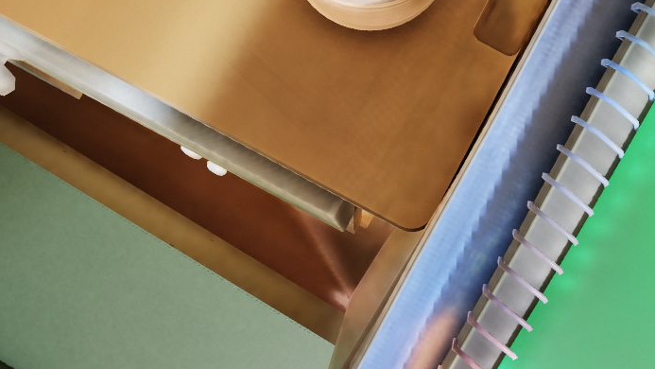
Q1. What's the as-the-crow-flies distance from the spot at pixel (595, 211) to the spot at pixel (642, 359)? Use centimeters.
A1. 3.0 centimeters

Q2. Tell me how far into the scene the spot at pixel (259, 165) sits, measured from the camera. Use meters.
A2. 0.327 meters

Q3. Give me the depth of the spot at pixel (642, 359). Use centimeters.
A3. 19.8 centimeters

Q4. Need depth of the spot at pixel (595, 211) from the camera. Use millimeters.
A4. 198 millimeters

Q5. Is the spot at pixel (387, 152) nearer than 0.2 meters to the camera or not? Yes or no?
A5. no

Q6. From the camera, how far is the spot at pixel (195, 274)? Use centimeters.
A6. 79.5 centimeters

